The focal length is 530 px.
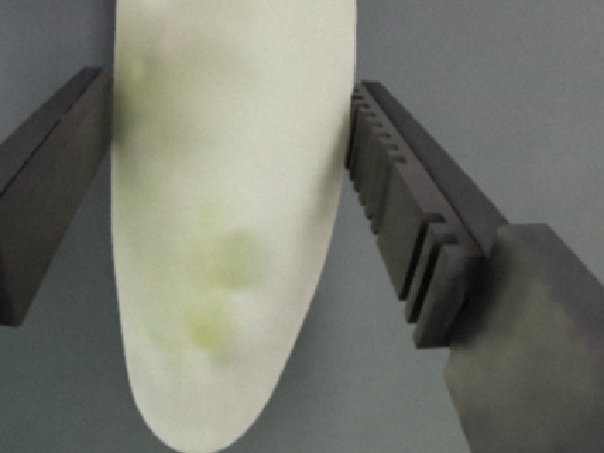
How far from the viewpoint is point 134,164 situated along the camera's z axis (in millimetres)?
79

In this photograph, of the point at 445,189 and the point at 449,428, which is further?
the point at 449,428

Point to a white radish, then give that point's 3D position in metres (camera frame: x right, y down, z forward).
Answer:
(192, 158), at (-0.016, -0.010, 0.075)

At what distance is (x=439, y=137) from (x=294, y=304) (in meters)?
0.113

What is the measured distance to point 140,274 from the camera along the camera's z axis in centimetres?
8.4

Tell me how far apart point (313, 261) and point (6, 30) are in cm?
13.7

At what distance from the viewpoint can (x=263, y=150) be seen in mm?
76

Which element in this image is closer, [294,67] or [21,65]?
[294,67]

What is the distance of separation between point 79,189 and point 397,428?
17.9 cm

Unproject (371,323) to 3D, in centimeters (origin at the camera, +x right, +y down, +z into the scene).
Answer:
(2.6, 3.6, 19.3)

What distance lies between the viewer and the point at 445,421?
0.688ft

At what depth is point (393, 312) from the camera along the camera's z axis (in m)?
0.193

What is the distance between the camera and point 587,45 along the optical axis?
0.601ft

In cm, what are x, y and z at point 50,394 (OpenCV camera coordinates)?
(-9.3, 6.9, 18.1)

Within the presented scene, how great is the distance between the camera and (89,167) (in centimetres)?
7.3

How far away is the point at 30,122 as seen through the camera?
6.3 cm

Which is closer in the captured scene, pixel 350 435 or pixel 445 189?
pixel 445 189
